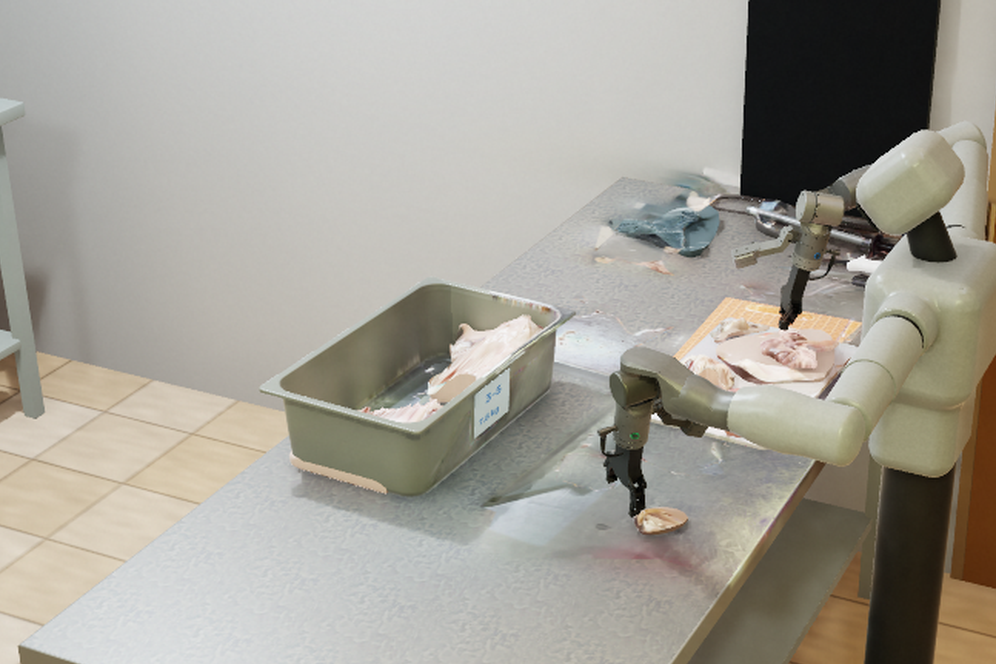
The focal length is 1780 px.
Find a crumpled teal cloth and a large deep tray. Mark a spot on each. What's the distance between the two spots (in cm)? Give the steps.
Crumpled teal cloth: pixel (698, 234), depth ≈ 404.4 cm
Large deep tray: pixel (345, 439), depth ≈ 298.9 cm
Gap in the image plane ≈ 71.5 cm
Depth gap = 404.4 - 298.9 = 105.5 cm
Total distance = √(gap in the image plane² + depth gap²) = √(71.5² + 105.5²) = 127.4 cm
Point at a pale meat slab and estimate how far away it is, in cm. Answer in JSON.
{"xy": [748, 353], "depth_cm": 345.5}
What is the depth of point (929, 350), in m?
2.917
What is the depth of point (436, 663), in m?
2.596
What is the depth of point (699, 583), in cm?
280.2
